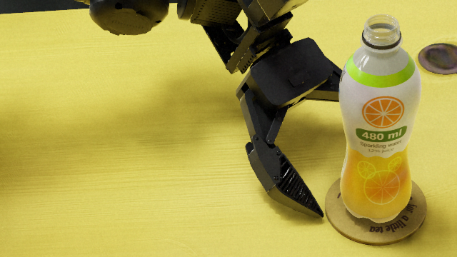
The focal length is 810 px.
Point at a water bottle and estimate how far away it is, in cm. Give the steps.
Pixel: (365, 86)
Endpoints: (342, 118), (415, 118)
Size in pixels = 415 - 342 = 73 px
True size ≈ 6.0 cm
Distance = focal length × true size / size in pixels = 810 × 6.0 / 73 = 66.6 cm
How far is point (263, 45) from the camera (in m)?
0.790
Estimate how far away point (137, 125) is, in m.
0.889
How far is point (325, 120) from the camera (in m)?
0.866
